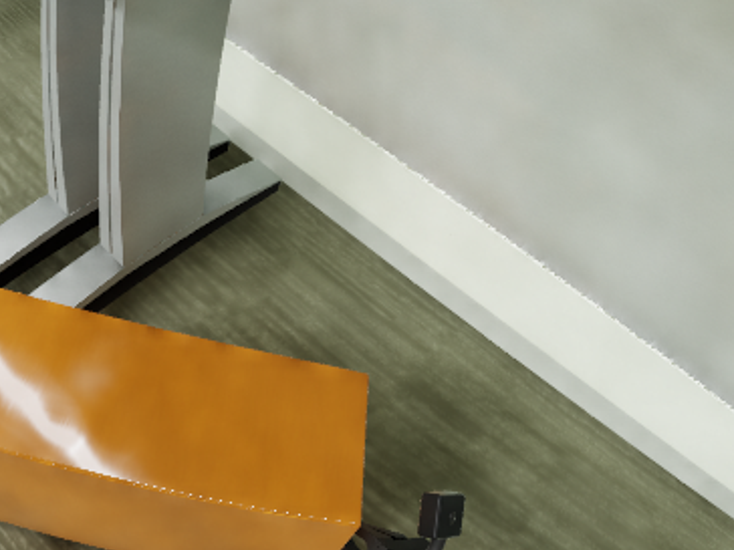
Estimate depth: the spot at (712, 172). In mm, please. Answer: 690 millimeters.
Tell me the distance from the viewpoint to the box at (11, 379). In mm, please. Answer: 525 millimeters.
Which is more close to camera, the spot at (396, 270) or the spot at (464, 522)? Answer: The spot at (464, 522).
Range to the spot at (380, 327) (mm)? Answer: 992 millimeters.
Checking: how far is the spot at (416, 474) from my camera right now (mm)? Answer: 855 millimeters.
Using depth, how far is the spot at (464, 522) from the box at (11, 379) (mm)? Answer: 582 millimeters.
